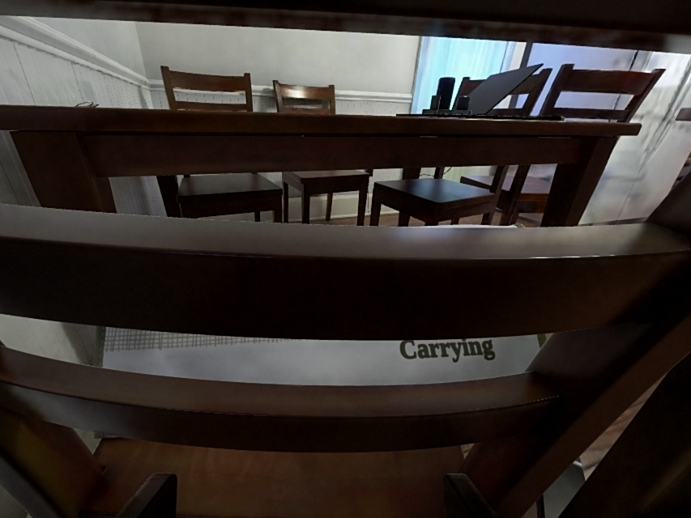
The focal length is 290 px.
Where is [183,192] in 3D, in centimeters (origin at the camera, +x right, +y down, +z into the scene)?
(-70.8, -29.0, 117.7)

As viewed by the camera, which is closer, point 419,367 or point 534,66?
point 419,367

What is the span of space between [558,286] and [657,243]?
42mm

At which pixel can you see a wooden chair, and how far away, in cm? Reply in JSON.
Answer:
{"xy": [642, 80], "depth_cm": 125.0}

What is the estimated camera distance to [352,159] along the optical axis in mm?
657

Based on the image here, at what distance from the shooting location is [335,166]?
0.648 metres

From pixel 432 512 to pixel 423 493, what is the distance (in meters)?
0.015

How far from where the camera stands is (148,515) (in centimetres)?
7.2

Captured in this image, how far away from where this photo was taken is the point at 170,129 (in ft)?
1.499

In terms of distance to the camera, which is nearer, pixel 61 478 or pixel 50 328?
pixel 61 478

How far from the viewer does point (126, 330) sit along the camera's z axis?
0.286 meters

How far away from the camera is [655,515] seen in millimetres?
364

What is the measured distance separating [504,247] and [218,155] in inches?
22.63

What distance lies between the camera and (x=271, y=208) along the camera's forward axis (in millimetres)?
1326

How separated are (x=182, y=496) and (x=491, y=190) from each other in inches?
62.29

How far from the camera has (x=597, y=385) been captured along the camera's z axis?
0.511ft

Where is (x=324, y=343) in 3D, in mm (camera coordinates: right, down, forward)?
(-28, 100, 339)

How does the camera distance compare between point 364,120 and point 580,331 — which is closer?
point 580,331
